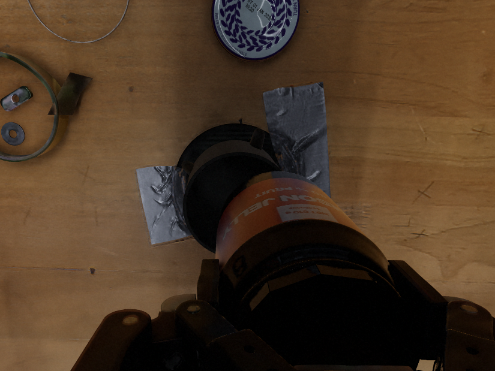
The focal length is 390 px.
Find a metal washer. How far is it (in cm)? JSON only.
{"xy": [19, 135], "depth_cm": 32.7}
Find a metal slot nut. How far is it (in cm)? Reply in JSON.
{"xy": [24, 90], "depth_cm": 31.3}
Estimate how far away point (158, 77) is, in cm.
31.4
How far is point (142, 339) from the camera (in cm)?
10.9
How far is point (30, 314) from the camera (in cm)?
38.6
